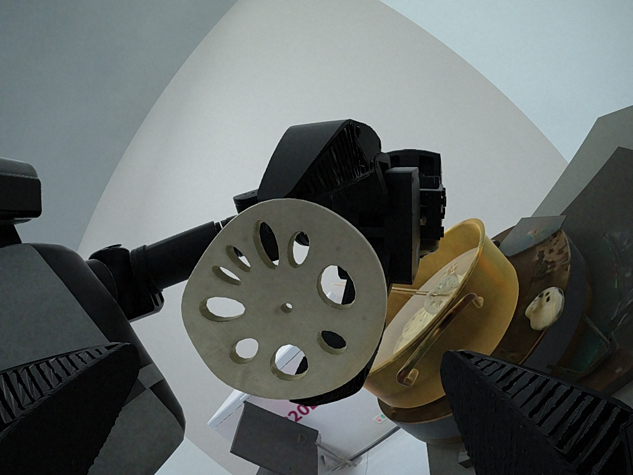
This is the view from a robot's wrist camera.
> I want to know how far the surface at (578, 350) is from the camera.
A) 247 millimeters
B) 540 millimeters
A
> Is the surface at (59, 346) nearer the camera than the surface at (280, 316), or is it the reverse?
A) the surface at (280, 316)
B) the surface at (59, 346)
A
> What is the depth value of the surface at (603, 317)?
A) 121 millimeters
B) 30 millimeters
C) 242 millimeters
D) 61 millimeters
C
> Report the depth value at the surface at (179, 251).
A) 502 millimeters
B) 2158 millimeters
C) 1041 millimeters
A
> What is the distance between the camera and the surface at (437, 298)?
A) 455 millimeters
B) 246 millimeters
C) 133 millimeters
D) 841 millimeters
A
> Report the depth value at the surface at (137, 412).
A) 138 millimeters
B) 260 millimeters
B
